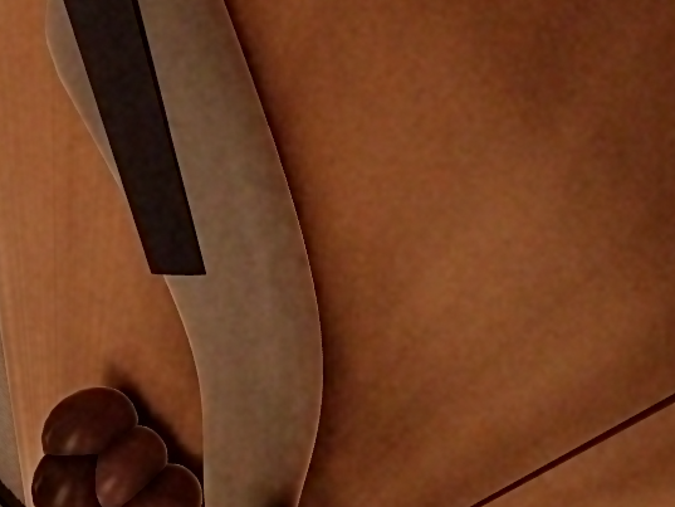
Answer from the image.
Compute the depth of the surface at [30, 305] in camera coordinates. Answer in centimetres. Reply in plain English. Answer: The surface at [30, 305] is at a depth of 11.2 cm.
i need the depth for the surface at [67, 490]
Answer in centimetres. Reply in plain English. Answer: The estimated depth of the surface at [67, 490] from the camera is 7.9 cm.
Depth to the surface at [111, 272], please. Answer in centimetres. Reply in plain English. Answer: The surface at [111, 272] lies at roughly 8.6 cm from the camera.
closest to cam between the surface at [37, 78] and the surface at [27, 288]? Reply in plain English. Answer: Of the surface at [37, 78] and the surface at [27, 288], the camera is closer to the surface at [37, 78].
